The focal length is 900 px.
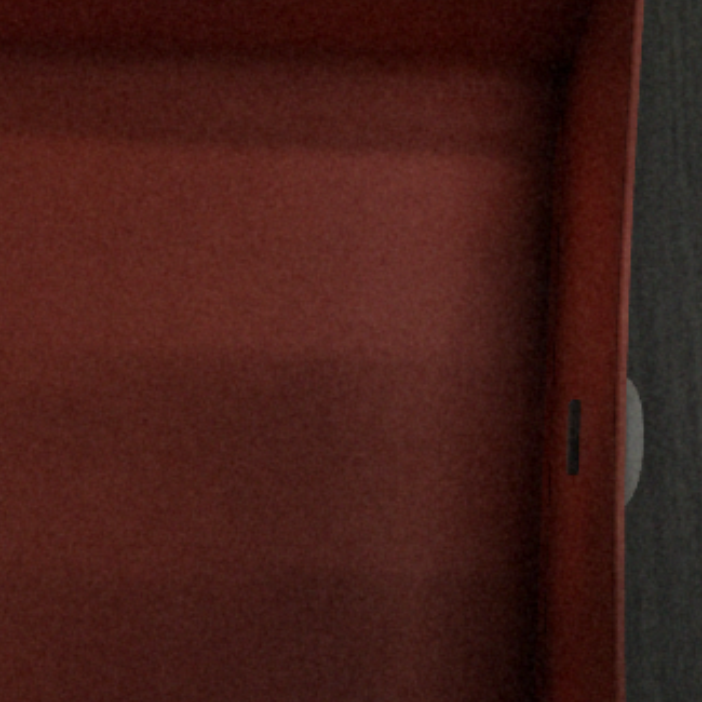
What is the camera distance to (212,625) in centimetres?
18.6

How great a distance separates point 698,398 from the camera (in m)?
0.196

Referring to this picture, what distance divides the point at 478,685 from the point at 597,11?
136 mm

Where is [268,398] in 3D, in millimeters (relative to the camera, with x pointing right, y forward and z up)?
(-18, 199, -11)

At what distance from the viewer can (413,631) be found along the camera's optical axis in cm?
18.4

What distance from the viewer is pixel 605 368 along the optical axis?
14.0cm

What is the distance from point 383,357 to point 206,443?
4.3cm

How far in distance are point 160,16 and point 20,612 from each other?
0.432ft

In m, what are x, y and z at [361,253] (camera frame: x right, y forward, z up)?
(0.003, 0.207, 0.021)

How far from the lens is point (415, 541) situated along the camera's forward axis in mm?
189

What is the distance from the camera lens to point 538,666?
0.179m

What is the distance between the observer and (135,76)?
21.8 centimetres

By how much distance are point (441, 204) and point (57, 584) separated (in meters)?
0.120

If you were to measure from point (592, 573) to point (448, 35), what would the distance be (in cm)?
12.2

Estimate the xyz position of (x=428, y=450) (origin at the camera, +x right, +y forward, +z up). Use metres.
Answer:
(0.017, 0.194, -0.022)

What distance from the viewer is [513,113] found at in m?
0.211

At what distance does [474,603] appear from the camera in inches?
7.29

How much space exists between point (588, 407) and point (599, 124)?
0.173 feet
